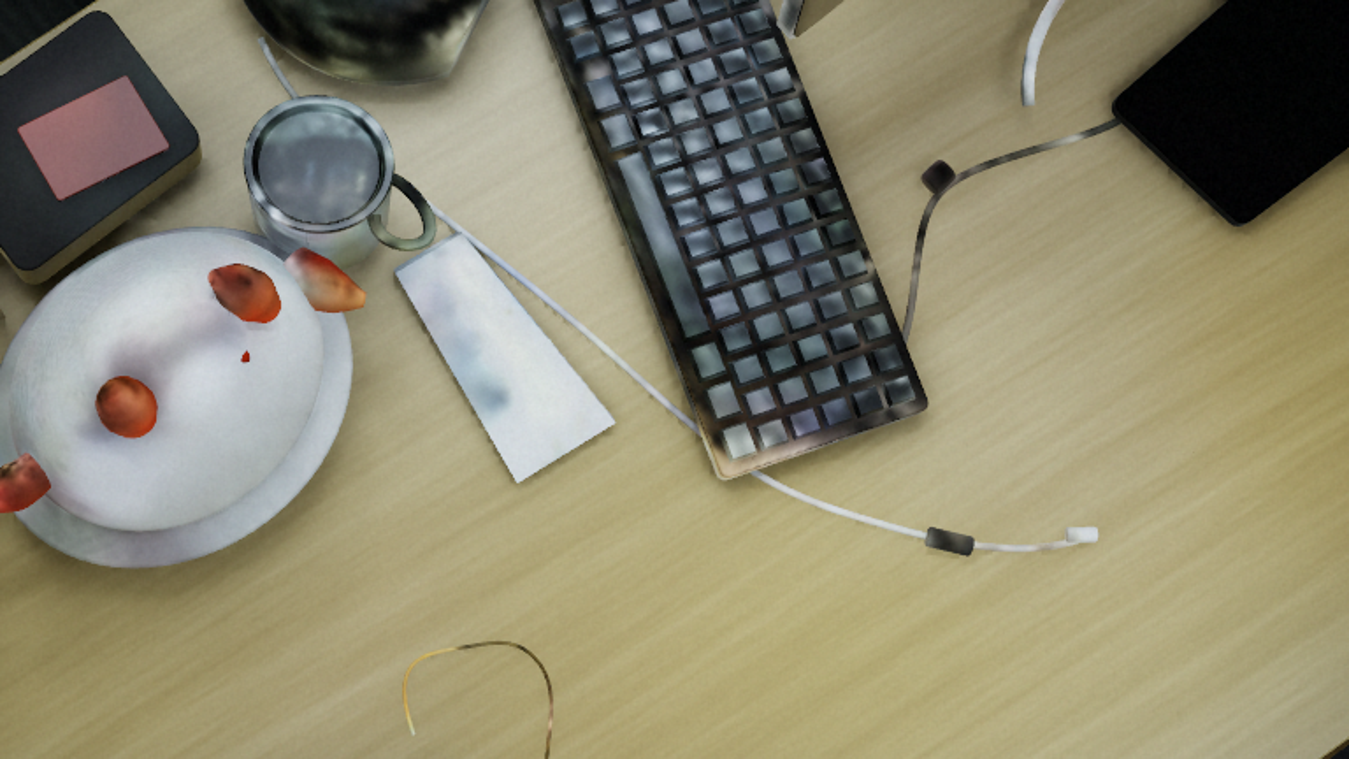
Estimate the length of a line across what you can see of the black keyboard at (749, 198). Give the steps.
True size ~ 13.1 cm
Endpoints: (627, 245), (835, 165)
Apparent size = sqrt((835 - 627)**2 + (245 - 165)**2) = 223 px
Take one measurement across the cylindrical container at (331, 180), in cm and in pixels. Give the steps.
True size ~ 7.9 cm
Endpoints: (251, 202), (394, 163)
Apparent size = sqrt((394 - 251)**2 + (202 - 163)**2) = 148 px
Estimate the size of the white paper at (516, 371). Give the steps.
True size ~ 14.2 cm
Endpoints: (437, 242), (566, 452)
Apparent size = sqrt((566 - 437)**2 + (452 - 242)**2) = 246 px
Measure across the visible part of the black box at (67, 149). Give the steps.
True size ~ 10.5 cm
Endpoints: (8, 70), (122, 222)
Apparent size = sqrt((122 - 8)**2 + (222 - 70)**2) = 190 px
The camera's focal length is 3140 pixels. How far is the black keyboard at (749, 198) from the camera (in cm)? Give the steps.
Depth = focal length * true size / apparent size = 3140 * 13.1 / 223 = 184.5 cm
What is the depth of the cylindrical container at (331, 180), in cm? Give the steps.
Depth = focal length * true size / apparent size = 3140 * 7.9 / 148 = 167.6 cm
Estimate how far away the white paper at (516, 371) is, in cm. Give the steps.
Depth = focal length * true size / apparent size = 3140 * 14.2 / 246 = 181.3 cm
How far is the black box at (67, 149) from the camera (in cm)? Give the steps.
Depth = focal length * true size / apparent size = 3140 * 10.5 / 190 = 173.5 cm
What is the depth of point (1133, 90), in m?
1.859
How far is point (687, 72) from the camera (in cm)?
182.0
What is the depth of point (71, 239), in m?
1.742
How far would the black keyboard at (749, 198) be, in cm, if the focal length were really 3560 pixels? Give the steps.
Depth = focal length * true size / apparent size = 3560 * 13.1 / 223 = 209.1 cm
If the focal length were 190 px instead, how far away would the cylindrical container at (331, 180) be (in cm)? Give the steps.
Depth = focal length * true size / apparent size = 190 * 7.9 / 148 = 10.1 cm
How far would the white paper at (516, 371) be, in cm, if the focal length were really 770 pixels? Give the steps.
Depth = focal length * true size / apparent size = 770 * 14.2 / 246 = 44.4 cm
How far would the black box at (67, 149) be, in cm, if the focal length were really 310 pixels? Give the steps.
Depth = focal length * true size / apparent size = 310 * 10.5 / 190 = 17.1 cm
